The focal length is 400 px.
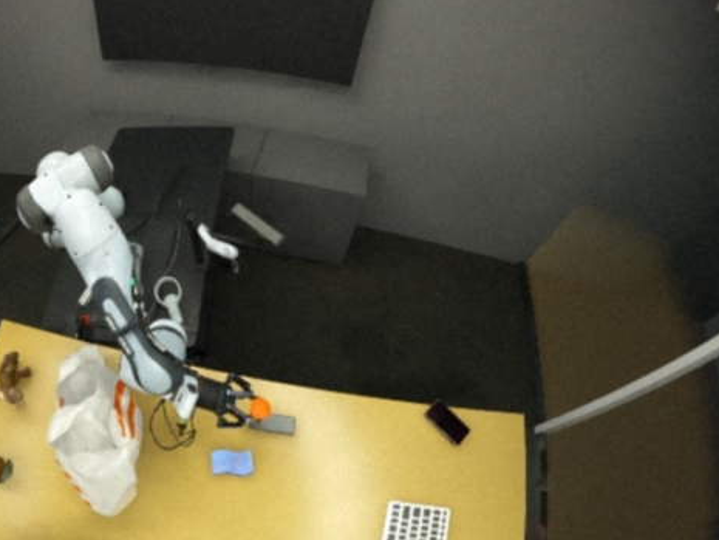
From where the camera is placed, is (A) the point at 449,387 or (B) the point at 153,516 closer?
(B) the point at 153,516

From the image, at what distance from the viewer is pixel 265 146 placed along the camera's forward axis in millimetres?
2094

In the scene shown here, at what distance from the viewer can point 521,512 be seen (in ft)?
3.347

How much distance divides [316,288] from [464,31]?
5.580ft

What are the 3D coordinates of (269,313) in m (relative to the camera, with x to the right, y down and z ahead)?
(-0.531, 0.254, 2.318)

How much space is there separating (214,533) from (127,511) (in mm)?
247

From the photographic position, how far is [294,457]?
995mm

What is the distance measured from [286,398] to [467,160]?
5.897 feet

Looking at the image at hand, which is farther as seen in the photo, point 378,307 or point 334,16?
point 378,307

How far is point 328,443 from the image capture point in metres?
1.038

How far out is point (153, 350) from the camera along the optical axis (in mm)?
644

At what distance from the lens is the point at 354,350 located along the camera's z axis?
2.314 m

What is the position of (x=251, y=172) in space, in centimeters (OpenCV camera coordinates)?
(-54.8, -50.6, 196.2)

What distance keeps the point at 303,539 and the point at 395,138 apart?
201.0 centimetres

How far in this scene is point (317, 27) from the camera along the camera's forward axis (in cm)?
162.7

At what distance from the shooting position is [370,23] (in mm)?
1655

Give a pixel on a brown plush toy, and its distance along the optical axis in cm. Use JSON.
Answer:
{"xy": [8, 392], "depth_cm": 76.1}
